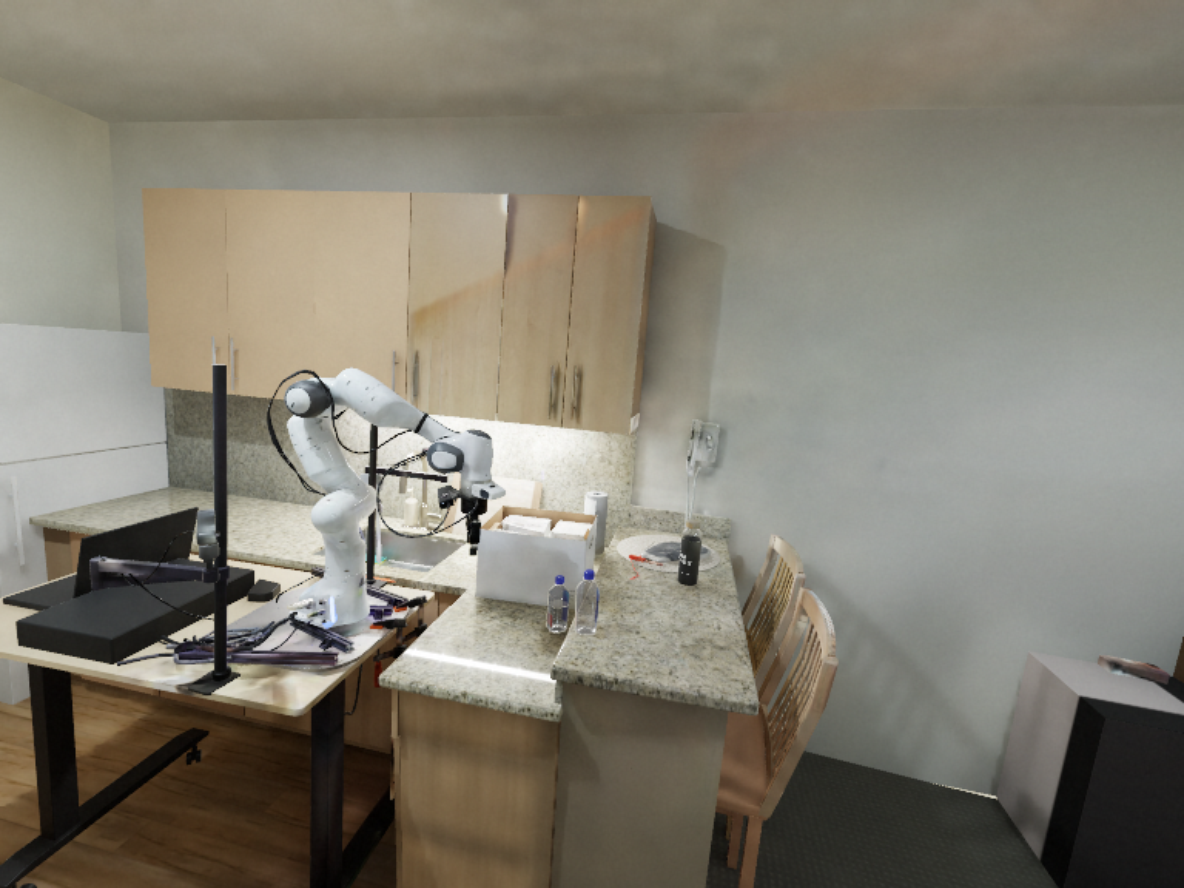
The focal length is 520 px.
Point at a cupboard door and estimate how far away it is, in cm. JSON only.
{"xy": [467, 289], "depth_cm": 214.3}
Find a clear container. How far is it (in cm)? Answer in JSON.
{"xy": [588, 588], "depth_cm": 143.4}
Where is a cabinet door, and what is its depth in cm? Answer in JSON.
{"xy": [524, 401], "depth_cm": 216.0}
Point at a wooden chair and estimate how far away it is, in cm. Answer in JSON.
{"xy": [751, 783], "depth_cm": 140.8}
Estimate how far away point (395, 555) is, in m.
2.561
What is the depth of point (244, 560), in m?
2.173
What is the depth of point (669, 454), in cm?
240.1
